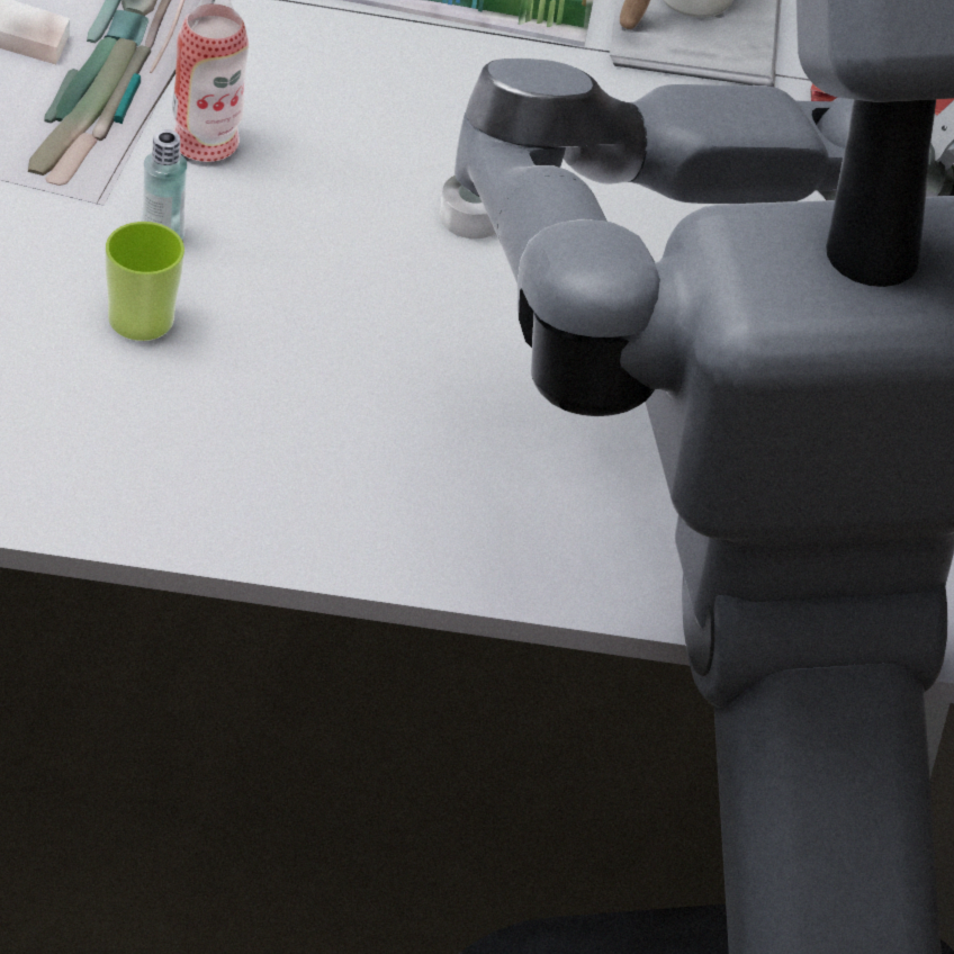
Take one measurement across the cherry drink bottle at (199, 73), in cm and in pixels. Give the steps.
True size ≈ 6.7 cm
Endpoints: (175, 72), (245, 77)
Size in pixels = √((245 - 175)² + (77 - 72)²) = 70 px
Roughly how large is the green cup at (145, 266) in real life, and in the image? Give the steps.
True size ≈ 11.0 cm
Endpoints: (145, 221), (145, 340)
Size in pixels = 340 - 221 = 119 px
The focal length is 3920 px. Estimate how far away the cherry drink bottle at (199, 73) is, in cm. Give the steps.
Distance = focal length · true size / size in pixels = 3920 · 6.7 / 70 = 375.2 cm
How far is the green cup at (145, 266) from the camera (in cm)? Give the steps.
Distance = focal length · true size / size in pixels = 3920 · 11.0 / 119 = 362.4 cm
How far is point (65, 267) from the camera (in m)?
3.687
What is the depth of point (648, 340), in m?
3.036
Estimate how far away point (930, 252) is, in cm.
307.6
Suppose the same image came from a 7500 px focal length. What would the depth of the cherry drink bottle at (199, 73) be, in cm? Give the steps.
Distance = focal length · true size / size in pixels = 7500 · 6.7 / 70 = 717.9 cm
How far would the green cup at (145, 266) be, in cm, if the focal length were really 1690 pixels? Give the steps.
Distance = focal length · true size / size in pixels = 1690 · 11.0 / 119 = 156.2 cm
